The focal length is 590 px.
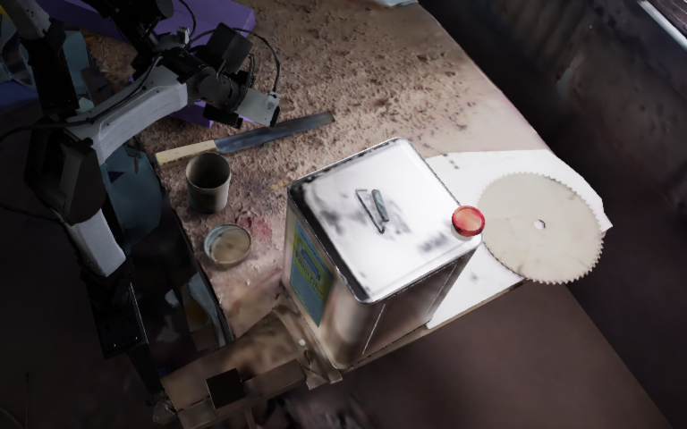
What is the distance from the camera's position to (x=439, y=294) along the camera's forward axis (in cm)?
106.0

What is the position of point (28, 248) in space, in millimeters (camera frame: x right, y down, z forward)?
(-1175, 128, 2214)

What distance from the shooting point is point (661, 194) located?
1.789m

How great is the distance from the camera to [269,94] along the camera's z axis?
105.6 cm

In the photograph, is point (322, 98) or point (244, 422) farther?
point (244, 422)

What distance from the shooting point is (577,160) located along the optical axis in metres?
2.045

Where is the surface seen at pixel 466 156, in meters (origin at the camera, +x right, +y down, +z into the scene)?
(0.300, -0.141, 1.449)

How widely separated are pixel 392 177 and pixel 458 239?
5.90 inches

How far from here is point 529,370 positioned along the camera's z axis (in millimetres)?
2158

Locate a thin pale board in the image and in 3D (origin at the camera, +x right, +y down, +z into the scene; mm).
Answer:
(470, 170), at (304, -106, 1429)

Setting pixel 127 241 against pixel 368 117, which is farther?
pixel 127 241

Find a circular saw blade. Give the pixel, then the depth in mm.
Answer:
[563, 262], 1320 mm

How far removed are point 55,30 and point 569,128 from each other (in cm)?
157.8

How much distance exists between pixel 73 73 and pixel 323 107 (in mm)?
1553

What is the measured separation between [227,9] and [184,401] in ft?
3.262

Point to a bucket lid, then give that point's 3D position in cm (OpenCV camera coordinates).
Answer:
[227,248], at (-24.0, 7.1, 122.9)

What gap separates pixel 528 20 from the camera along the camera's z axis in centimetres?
201.2

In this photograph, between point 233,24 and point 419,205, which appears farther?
point 233,24

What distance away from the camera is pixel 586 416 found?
209.4 cm

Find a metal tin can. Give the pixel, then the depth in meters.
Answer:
(359,283), 0.867 meters

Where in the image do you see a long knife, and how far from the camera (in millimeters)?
(237,139), 1387 millimeters

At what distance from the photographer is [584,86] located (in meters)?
1.900
